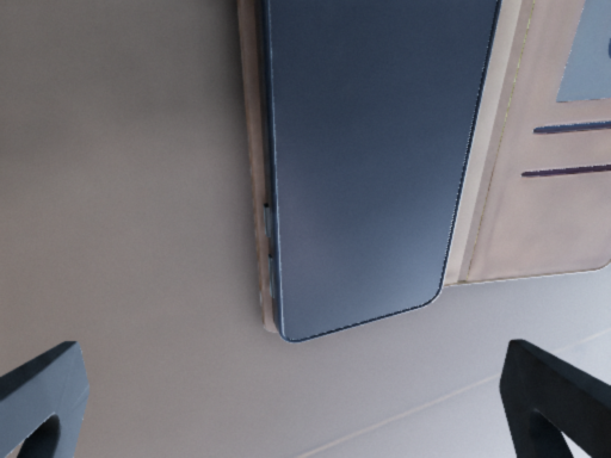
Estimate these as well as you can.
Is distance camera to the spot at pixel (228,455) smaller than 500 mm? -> yes
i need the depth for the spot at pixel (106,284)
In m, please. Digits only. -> 0.204
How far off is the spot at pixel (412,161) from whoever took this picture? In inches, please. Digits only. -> 7.9
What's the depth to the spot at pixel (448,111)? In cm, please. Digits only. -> 19.3
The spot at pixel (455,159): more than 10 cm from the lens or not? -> yes
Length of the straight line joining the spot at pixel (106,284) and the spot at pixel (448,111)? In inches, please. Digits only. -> 5.4
